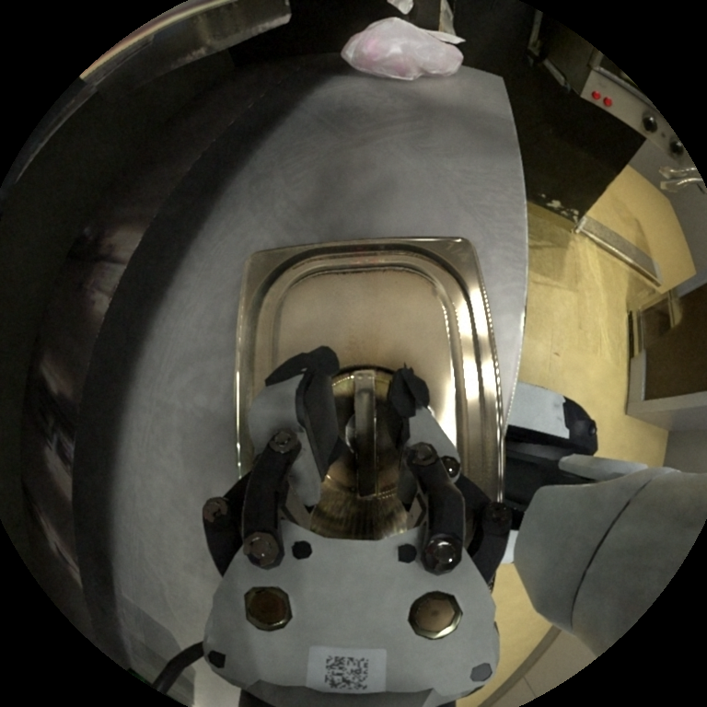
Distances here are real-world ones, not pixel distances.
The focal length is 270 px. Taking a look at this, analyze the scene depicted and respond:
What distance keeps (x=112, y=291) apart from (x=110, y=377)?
10.4cm

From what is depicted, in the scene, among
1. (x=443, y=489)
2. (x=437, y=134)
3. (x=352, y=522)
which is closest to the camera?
(x=443, y=489)

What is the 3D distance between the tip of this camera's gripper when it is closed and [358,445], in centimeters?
3.5

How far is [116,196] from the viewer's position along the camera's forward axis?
267 mm

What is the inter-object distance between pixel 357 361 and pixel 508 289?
0.133m

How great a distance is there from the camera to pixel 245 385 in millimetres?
160

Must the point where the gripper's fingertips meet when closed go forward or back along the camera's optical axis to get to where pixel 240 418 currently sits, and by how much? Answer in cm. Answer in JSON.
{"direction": "forward", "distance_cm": 2.7}

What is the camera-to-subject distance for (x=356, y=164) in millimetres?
219

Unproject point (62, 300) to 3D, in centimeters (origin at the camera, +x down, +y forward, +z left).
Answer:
(-8.2, 23.2, 45.0)

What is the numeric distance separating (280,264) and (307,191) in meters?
0.096

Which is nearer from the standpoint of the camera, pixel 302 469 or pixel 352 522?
pixel 302 469

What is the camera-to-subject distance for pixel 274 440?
76mm

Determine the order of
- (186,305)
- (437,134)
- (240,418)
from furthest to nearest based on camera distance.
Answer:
1. (437,134)
2. (186,305)
3. (240,418)

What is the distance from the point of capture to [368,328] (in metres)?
0.153

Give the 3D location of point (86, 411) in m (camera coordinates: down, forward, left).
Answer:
(0.065, 0.188, 0.297)

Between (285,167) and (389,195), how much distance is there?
0.118 metres

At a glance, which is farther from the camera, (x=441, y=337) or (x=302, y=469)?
(x=441, y=337)

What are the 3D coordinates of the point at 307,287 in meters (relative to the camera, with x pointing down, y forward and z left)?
(-0.041, 0.162, 0.029)

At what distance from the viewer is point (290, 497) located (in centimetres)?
6.8

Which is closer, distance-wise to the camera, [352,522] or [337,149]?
[352,522]

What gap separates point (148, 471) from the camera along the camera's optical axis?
0.559ft

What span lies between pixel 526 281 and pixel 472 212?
0.076 m

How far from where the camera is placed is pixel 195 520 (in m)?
0.159

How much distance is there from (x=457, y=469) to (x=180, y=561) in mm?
246

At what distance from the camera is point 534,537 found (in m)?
0.238

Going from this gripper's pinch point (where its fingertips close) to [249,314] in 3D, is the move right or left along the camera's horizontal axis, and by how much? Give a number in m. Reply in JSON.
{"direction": "left", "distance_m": 0.075}

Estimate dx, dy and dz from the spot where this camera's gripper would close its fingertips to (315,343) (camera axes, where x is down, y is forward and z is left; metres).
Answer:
(-0.019, 0.024, 0.027)
